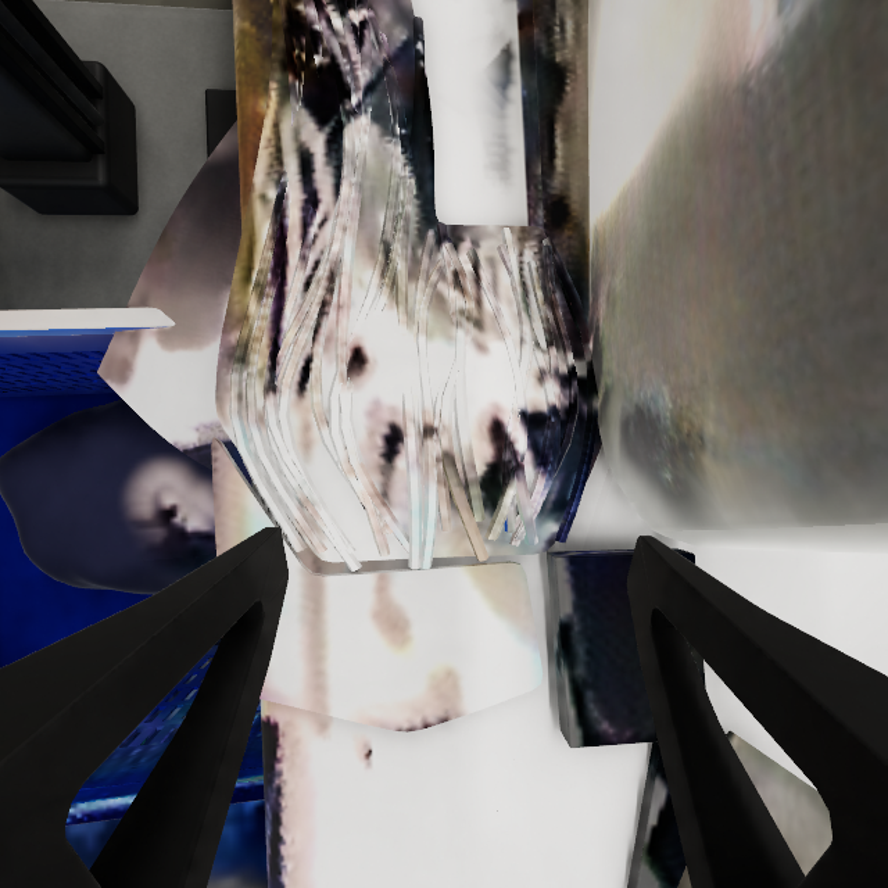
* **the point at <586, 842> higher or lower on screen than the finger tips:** Lower
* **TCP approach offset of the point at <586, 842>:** 0.8in
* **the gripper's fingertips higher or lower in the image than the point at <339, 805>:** Higher
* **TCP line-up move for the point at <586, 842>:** Right 2.0in, then down 7.1in
